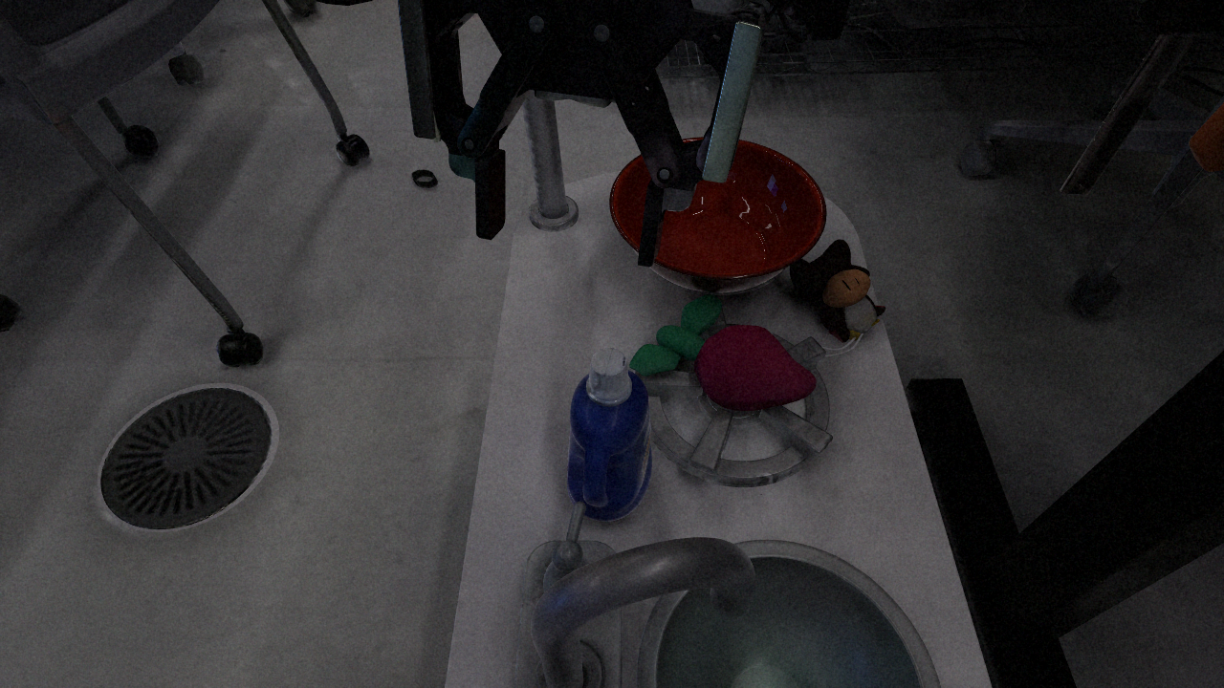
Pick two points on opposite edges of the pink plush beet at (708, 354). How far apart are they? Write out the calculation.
Physical size ≈ 10.4 cm
Edges: (663, 325), (785, 405)
Size in the image = sqrt((785 - 663)^2 + (405 - 325)^2) = 146 px
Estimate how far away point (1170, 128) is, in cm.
112.6
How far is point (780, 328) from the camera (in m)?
0.53
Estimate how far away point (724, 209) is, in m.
0.57
